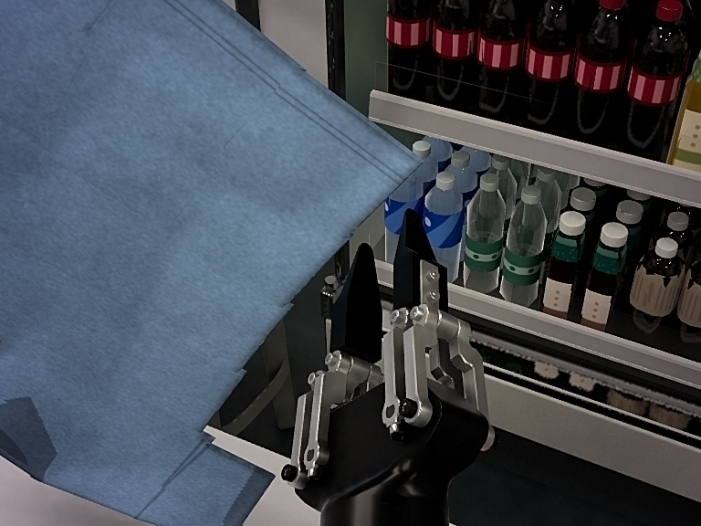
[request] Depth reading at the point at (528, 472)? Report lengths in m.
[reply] About 1.8 metres from the camera.
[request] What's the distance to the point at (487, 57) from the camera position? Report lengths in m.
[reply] Close to 1.4 metres.
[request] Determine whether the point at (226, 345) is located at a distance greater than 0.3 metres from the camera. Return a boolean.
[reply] True
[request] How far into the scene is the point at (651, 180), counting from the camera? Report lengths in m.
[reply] I'd estimate 1.3 metres.
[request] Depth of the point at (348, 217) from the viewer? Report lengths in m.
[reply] I'd say 0.5 metres.
